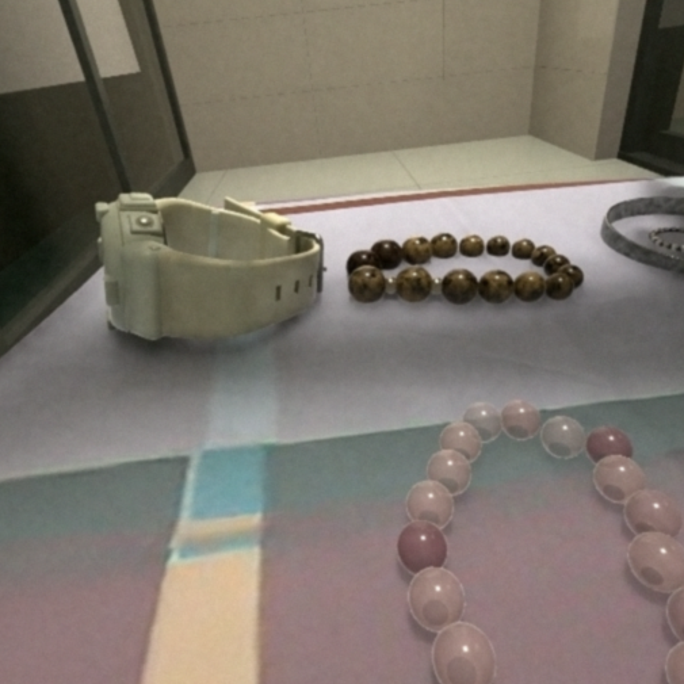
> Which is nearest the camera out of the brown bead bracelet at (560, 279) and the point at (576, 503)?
The closer one is the point at (576, 503).
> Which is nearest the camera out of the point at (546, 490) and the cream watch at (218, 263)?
The closer one is the point at (546, 490).
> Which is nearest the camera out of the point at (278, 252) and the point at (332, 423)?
The closer one is the point at (332, 423).
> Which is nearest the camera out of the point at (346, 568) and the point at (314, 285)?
The closer one is the point at (346, 568).
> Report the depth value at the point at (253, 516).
Approximately 8.6 cm.
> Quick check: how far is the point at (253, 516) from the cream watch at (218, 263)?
My estimate is 6.0 cm.
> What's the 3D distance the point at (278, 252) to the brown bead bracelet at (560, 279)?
About 8.7 cm apart.
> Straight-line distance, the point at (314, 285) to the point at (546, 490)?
It's about 8.6 cm.
